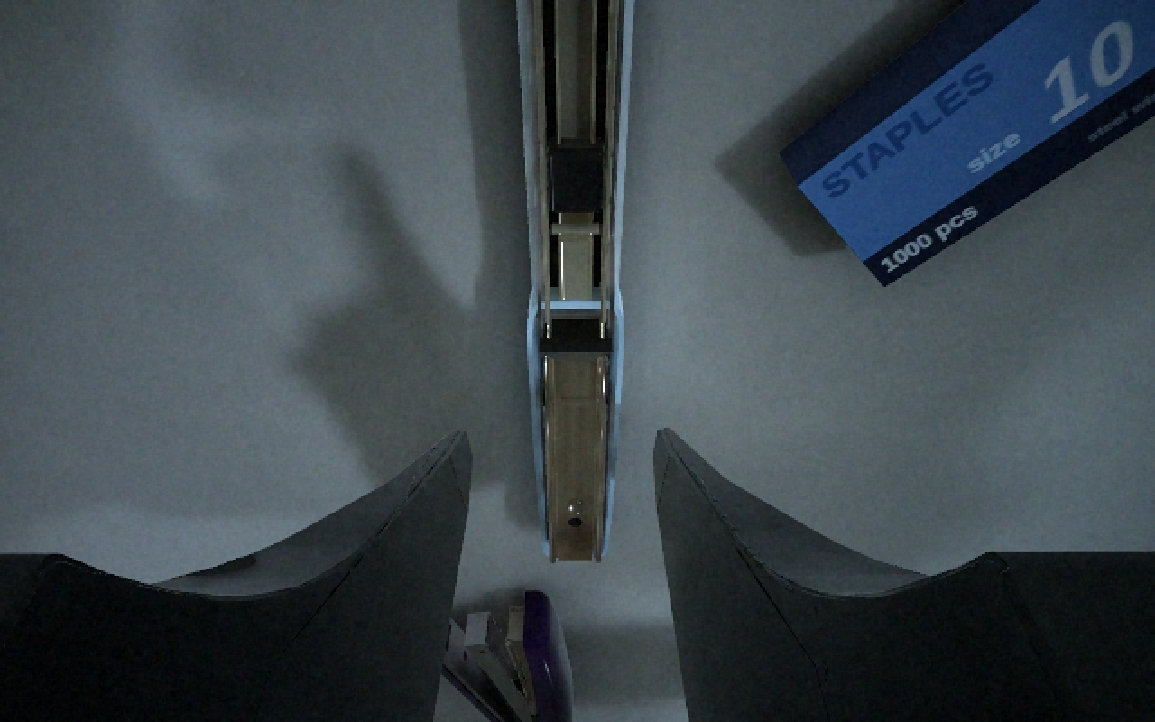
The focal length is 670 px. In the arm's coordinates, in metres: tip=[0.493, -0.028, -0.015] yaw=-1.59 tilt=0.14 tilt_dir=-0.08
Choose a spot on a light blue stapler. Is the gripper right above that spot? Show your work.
Light blue stapler: pixel (589, 42)
Spot straight below the gripper: (560, 401)
Offset right in the picture ≈ 0.007 m
Offset up in the picture ≈ 0.076 m
Picture right, in the arm's axes = (cos(yaw), sin(yaw)) = (cos(-1.59), sin(-1.59)) = (-0.019, -1.000)
Picture up, in the arm's axes = (-sin(yaw), cos(yaw)) = (1.000, -0.019)
Move = offset right · picture right + offset up · picture up = 0.007 · (-0.019, -1.000) + 0.076 · (1.000, -0.019) = (0.076, -0.008) m
Target = tip + move = (0.493, -0.028) + (0.076, -0.008) = (0.569, -0.036) m
Length of the move = √(0.076² + (-0.008)²) = 0.076 m
Lined up (within 0.02 m)? 0.076 ≥ 0.02, so no
